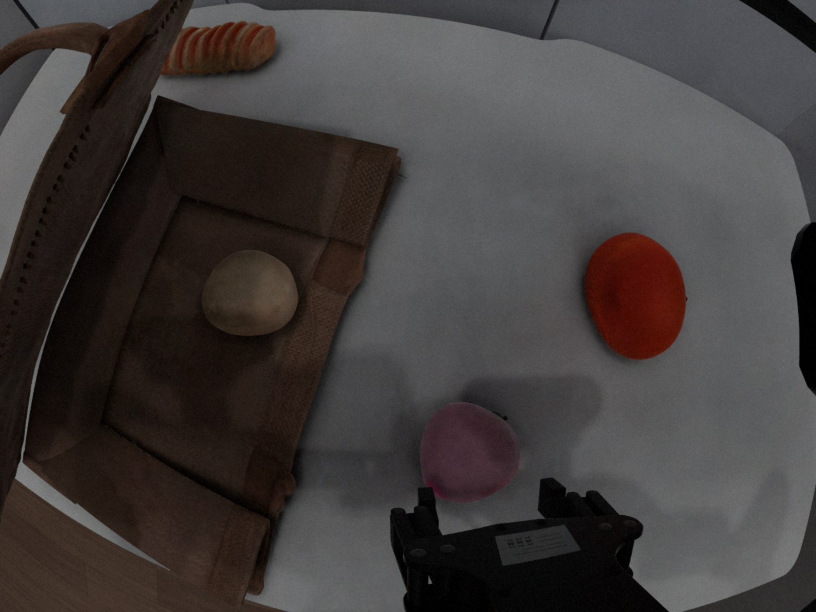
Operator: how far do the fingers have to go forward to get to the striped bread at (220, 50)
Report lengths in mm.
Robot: Close to 89 millimetres.
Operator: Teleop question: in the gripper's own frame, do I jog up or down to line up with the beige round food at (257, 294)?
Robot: It's up.
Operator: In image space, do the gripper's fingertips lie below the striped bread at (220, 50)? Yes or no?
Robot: Yes.
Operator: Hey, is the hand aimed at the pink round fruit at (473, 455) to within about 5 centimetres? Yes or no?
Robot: Yes
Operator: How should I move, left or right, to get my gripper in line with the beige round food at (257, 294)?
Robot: For the beige round food at (257, 294), it's left.
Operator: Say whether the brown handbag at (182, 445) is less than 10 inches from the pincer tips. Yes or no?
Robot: Yes
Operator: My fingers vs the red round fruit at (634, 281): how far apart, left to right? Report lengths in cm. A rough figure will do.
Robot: Something like 12 centimetres right.
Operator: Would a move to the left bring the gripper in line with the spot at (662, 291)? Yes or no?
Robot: No
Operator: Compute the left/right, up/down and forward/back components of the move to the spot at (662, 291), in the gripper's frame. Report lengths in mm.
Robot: Go 137 millimetres right, 114 millimetres up and 37 millimetres forward.
